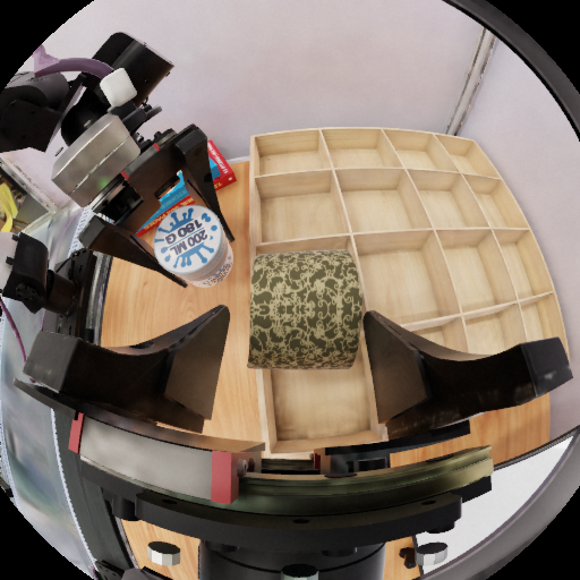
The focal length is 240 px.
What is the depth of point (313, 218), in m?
0.32
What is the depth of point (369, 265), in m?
0.29
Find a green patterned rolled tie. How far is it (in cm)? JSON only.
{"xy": [286, 310], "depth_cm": 14.3}
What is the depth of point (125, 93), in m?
0.07
